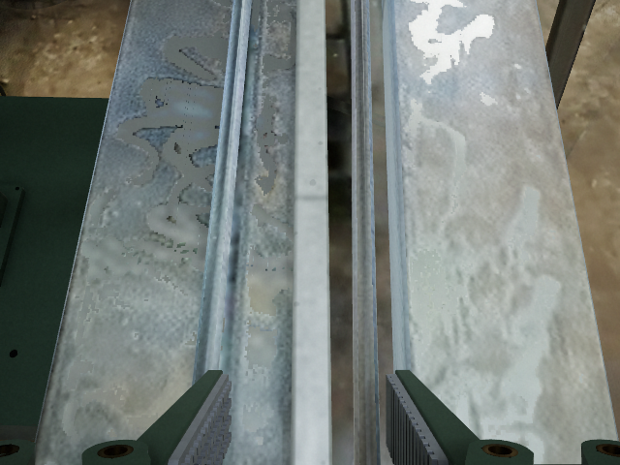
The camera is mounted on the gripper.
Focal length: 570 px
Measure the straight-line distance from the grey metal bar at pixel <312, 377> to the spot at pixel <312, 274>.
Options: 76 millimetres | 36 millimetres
36 millimetres
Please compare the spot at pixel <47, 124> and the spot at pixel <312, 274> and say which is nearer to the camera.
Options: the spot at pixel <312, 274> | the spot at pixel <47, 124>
the spot at pixel <312, 274>
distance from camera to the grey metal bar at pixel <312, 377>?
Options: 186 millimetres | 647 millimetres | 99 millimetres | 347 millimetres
186 millimetres
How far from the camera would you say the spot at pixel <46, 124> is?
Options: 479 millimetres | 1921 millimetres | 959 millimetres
959 millimetres
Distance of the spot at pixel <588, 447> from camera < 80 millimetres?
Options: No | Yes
No
